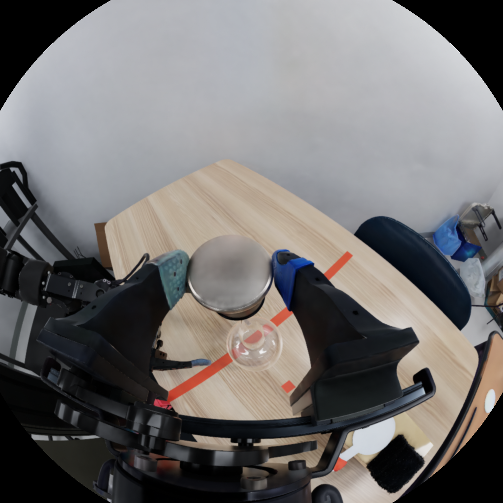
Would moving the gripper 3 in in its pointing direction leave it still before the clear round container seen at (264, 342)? No
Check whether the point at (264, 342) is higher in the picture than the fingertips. No
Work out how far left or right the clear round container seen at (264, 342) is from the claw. 1.2 in right
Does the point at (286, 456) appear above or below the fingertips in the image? Below
